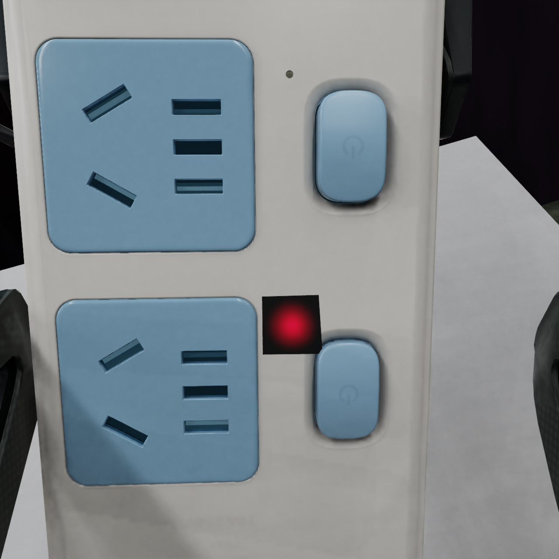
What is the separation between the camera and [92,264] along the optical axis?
8.9 centimetres

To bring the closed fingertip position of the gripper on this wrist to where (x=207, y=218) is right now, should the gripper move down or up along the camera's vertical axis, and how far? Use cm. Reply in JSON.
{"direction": "up", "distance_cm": 1.7}

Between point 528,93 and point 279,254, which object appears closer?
point 279,254

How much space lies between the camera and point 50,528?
3.82 inches

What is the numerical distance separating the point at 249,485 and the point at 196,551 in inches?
0.64

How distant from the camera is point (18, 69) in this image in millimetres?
84

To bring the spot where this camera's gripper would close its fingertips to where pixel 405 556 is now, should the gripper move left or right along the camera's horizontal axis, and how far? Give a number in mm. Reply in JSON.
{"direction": "right", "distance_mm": 23}

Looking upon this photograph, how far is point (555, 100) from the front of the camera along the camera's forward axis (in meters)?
1.25

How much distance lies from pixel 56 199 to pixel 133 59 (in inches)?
1.01

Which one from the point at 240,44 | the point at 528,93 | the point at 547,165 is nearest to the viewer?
the point at 240,44

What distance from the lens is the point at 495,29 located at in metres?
1.14

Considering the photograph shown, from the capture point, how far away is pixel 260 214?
0.09 meters

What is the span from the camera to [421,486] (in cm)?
9.9

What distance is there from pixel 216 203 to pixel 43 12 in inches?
1.55

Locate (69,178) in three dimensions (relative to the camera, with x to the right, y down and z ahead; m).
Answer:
(-0.034, -0.016, 0.086)

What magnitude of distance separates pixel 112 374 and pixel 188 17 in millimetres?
60

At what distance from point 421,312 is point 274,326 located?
2.6 centimetres

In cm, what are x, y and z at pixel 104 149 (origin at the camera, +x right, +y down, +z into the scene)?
(-2.8, -2.1, 8.6)

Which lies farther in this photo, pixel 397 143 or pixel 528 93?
pixel 528 93

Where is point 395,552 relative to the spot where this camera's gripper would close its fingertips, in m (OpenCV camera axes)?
(0.021, 0.044, 0.000)

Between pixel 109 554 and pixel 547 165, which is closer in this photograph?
pixel 109 554

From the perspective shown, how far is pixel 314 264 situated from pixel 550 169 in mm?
1459

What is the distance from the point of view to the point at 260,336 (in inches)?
3.62

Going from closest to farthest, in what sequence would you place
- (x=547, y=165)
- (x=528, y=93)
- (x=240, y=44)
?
(x=240, y=44)
(x=528, y=93)
(x=547, y=165)

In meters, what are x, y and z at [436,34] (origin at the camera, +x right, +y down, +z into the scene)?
(0.025, -0.040, 0.086)

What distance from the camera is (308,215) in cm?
8.9

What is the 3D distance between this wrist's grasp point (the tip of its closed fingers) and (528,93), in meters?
1.36
